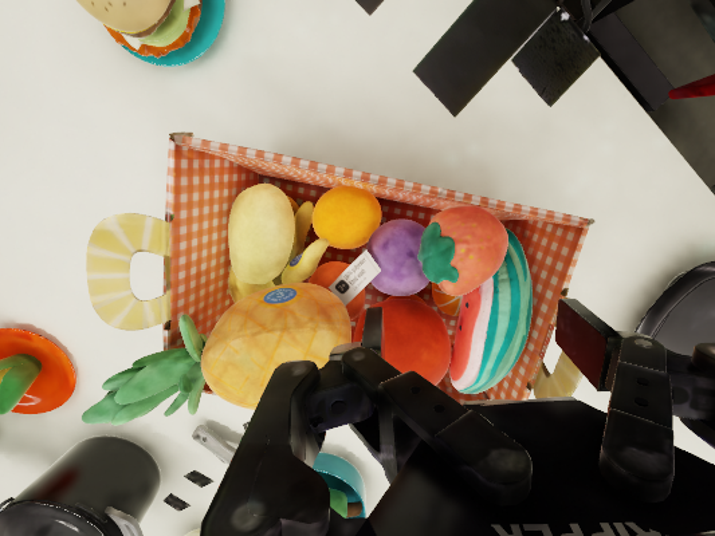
Question: camera distance: the surface at [157, 460] less than the black pot at [91, 481]?
Answer: No

Question: If I'm looking through this camera, how far away is the light red fruit at [464, 241]? Tell me briefly.
Answer: Approximately 203 mm.

Question: closer one? the toy food at [162, 34] / the pineapple at [242, 361]
Answer in a sentence.
Answer: Pretty sure it's the pineapple.

Question: Can you tell how far the yellow fruit at [281, 259] is from the camera? Tell me briefly.
Answer: Roughly 279 mm from the viewpoint.

Question: What is the Euclidean distance between the yellow fruit at [281, 259] and the pineapple at [242, 361]? Answer in a sentence.
Answer: I'd say 83 mm.

Question: I'm wondering how far the black pot at [91, 481] is from the toy food at [162, 34]. Tell me briefly.
Answer: About 401 mm, straight-line.

Question: i need the depth for the surface at [420, 95]
Tell me briefly.
Answer: Depth: 293 mm.

